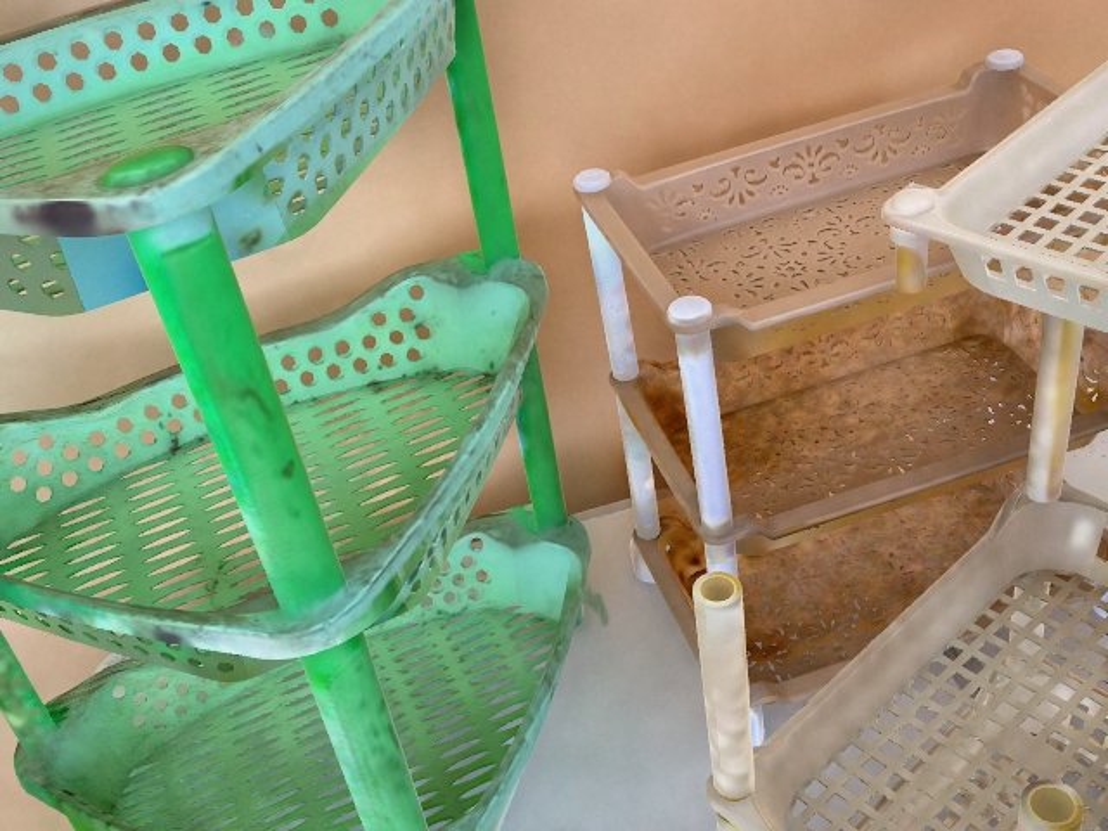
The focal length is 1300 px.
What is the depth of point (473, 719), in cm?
85.8
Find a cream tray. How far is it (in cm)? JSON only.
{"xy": [984, 191], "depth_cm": 60.9}
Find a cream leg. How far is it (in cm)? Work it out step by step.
Position in the image: (722, 622)
Edges: (702, 686), (747, 683)
Size in pixels = sqrt((747 - 702)^2 + (686 - 683)^2) = 45 px
Physical size: about 1.9 cm
Depth = focal length * physical size / size in pixels = 1300 * 1.9 / 45 = 54.9 cm
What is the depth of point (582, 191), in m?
0.780
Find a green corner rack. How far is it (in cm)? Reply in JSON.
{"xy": [149, 219], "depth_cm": 44.1}
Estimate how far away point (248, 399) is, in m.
0.500
